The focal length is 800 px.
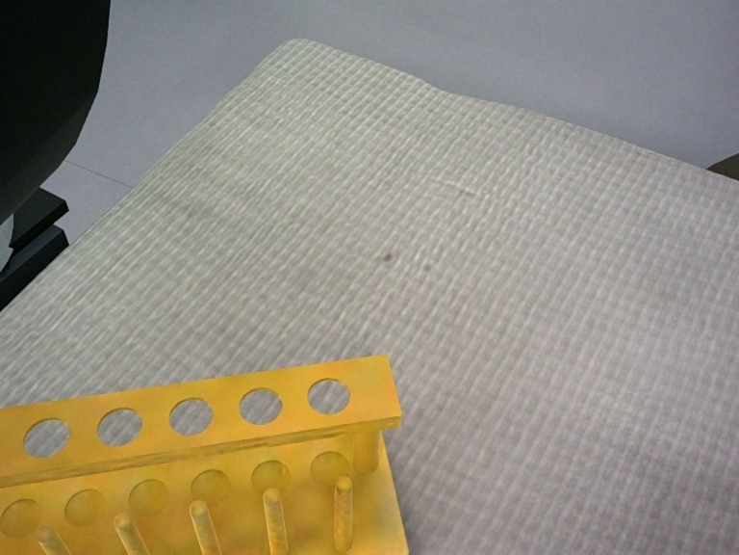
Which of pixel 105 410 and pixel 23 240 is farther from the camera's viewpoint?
pixel 23 240

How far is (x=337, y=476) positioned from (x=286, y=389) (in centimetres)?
7.7

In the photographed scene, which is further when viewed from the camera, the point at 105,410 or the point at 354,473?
the point at 354,473

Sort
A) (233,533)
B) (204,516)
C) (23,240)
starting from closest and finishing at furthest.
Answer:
1. (204,516)
2. (233,533)
3. (23,240)

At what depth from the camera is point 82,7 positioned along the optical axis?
0.065 meters

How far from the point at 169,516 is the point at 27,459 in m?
0.084

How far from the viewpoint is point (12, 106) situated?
0.203ft

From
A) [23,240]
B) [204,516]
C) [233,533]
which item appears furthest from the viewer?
[23,240]

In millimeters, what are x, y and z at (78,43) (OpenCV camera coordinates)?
(-24, -19, 67)

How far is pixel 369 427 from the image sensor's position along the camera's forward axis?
0.358 m

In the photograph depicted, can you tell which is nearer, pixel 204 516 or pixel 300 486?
pixel 204 516

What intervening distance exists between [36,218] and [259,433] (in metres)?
0.275

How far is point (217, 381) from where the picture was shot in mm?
365

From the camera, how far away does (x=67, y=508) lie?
0.398 meters

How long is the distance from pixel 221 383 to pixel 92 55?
305mm

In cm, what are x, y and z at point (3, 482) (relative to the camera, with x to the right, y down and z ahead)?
(-15.3, 8.5, 33.5)

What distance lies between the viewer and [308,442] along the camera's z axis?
42.3 centimetres

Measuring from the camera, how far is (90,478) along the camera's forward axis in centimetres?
40.6

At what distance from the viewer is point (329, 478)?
0.414 metres

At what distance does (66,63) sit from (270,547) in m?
0.339

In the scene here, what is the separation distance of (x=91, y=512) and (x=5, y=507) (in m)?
0.042

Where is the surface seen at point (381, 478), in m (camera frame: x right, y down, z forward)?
(0.006, 0.103, 0.411)

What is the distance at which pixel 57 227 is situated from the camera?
541mm
